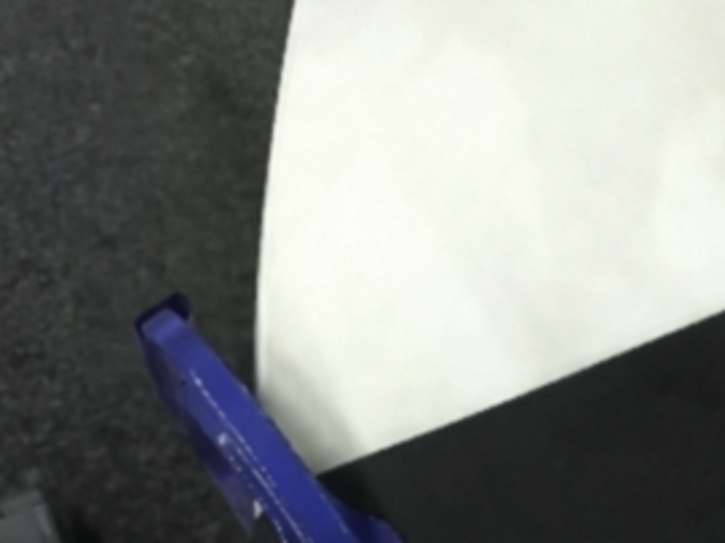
In three-dimensional space, how far apart are the spot at (547, 28) and the spot at (688, 255)? (in inches) Round it.
3
How far back from the lens is the spot at (688, 255)? (in inches) Round it.
11
the depth at the spot at (667, 17)? (in inches) Round it.
12
Please determine whether the spot at (335, 528) is closer to the camera than the spot at (547, 28).
Yes
Checking: how far is the spot at (327, 365) from the spot at (723, 193)? (in inches) Round it.
5
Please estimate how far the spot at (694, 282) lies from the spot at (667, 17). (in inches) Round it.
3
Estimate the distance between the camera and the spot at (327, 365). (in inches) Round it.
10
